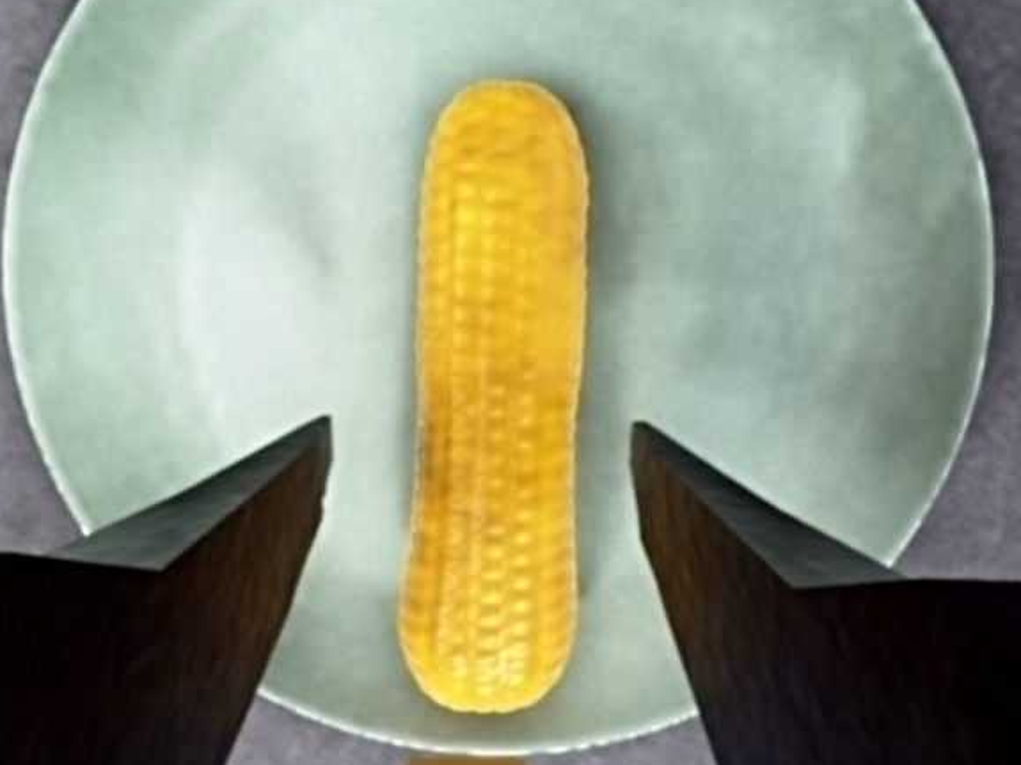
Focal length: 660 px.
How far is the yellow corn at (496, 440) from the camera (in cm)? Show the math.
Actual span ≈ 12.4 cm
Endpoints: (481, 711), (516, 81)
Span in pixels = sqrt((516 - 481)^2 + (711 - 81)^2) = 631 px
Distance = focal length * actual span / span in pixels = 660 * 12.4 / 631 = 13.0 cm
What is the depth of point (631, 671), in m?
0.156
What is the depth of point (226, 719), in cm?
9.2
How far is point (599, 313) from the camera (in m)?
0.156
